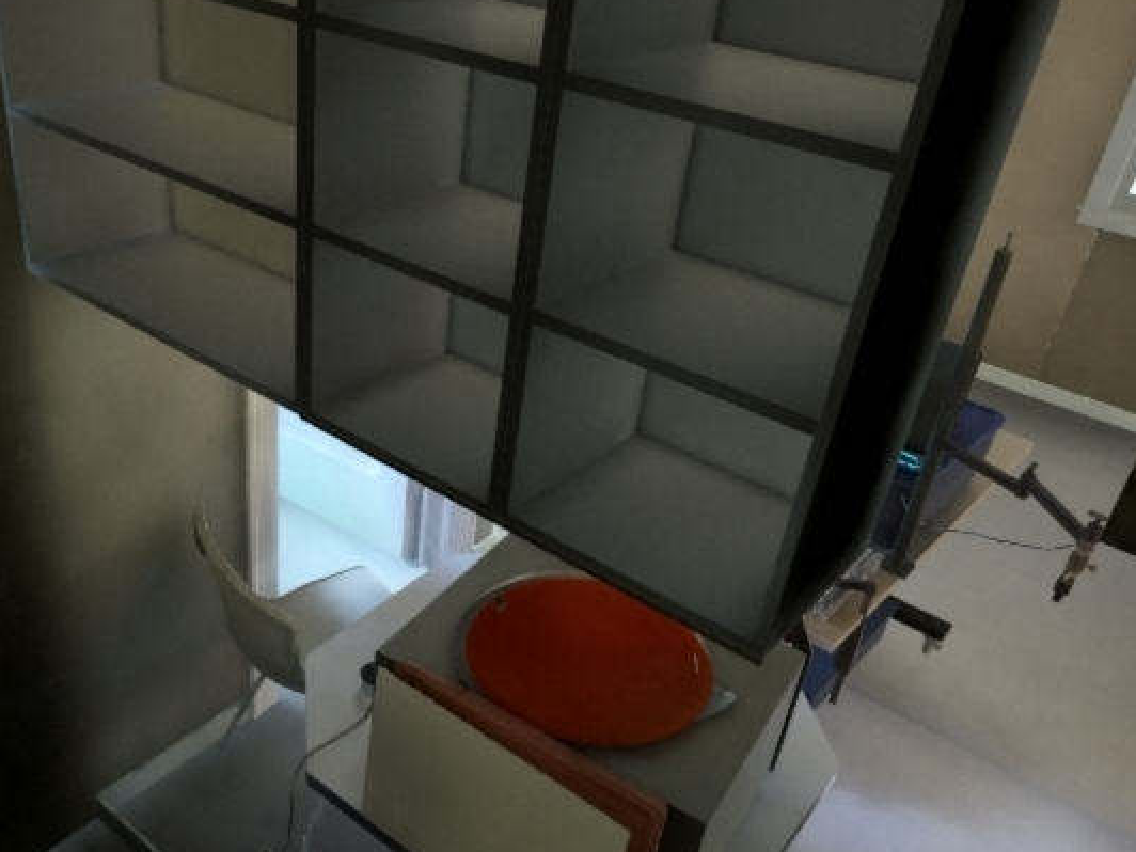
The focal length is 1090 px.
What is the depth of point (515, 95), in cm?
144.8
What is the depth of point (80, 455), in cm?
214.6
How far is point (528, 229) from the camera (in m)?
1.149
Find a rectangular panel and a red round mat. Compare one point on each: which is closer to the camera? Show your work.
Rectangular panel: at (569, 848), depth ≈ 150.3 cm
Red round mat: at (622, 669), depth ≈ 167.3 cm
Depths: 150.3 < 167.3
Closer to the camera: rectangular panel
